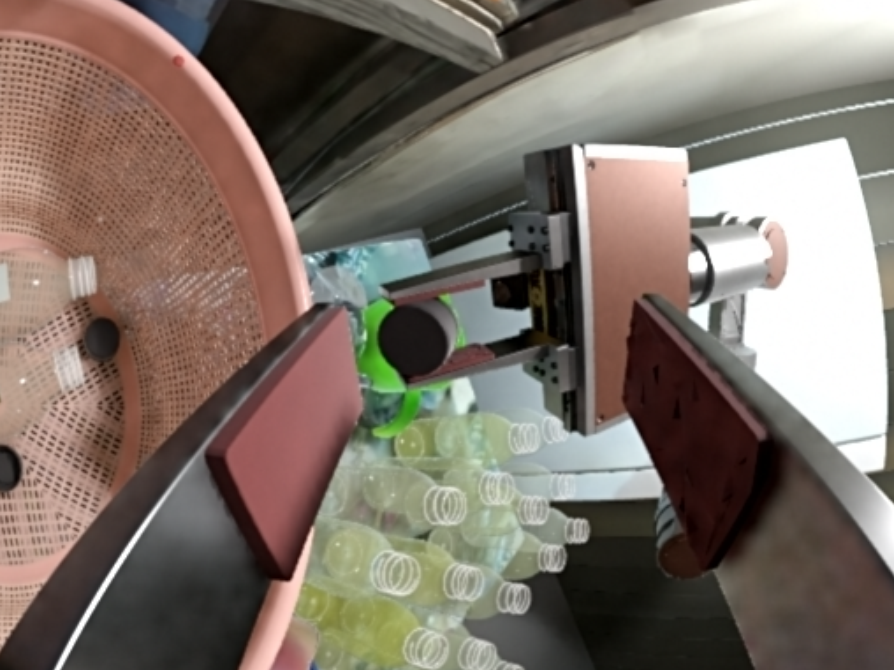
How much approach distance remains between the fingertips and the clear bottle seen at (25,389)?
A: 4cm
B: 2cm
C: 6cm
D: 1cm

C

Tell me the sideways distance I'd have to cover to line up with the clear bottle seen at (25,389).
A: right: 29cm
B: left: 29cm

B

If the end effector should aim straight at the pink colander seen at (236,185), what in-plane move is needed?
A: right: 14cm and down: 3cm
B: left: 14cm and down: 3cm
C: left: 14cm and up: 3cm
D: right: 14cm and up: 3cm

C

In which lateral direction, left or right, does the point at (618,243) sit relative to the gripper?
A: right
B: left

A

In a straight line, how far is the point at (490,357) from the fingertips?
A: 12cm
B: 57cm
C: 26cm

A

The point at (426,320), left of the hand or right of it?
A: left
B: right

A

